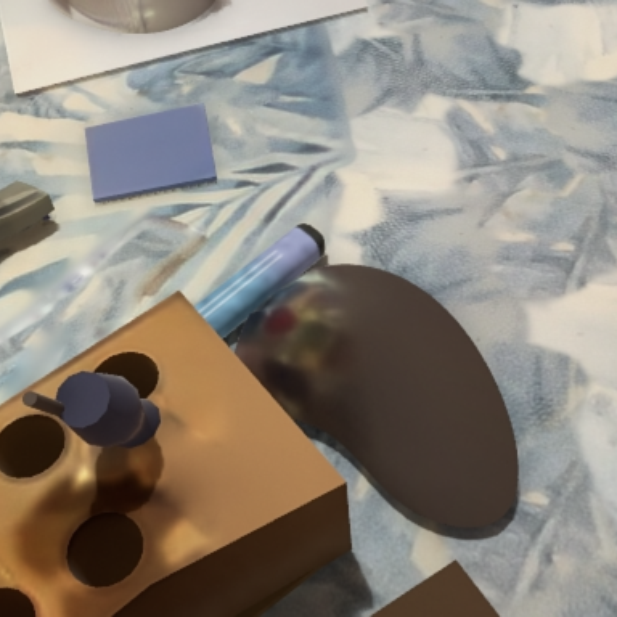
Q1. Give me the direct distance from the large purple square tile at column 118, row 166 to the blue screwdriver at column 111, row 402. [centimeters]
A1. 23.3 cm

Q2. would the large purple square tile be more than 4 cm across
Yes or no?
A2. Yes

Q3. Which is farther away in this picture, the large purple square tile or the blue screwdriver?
A3. The large purple square tile

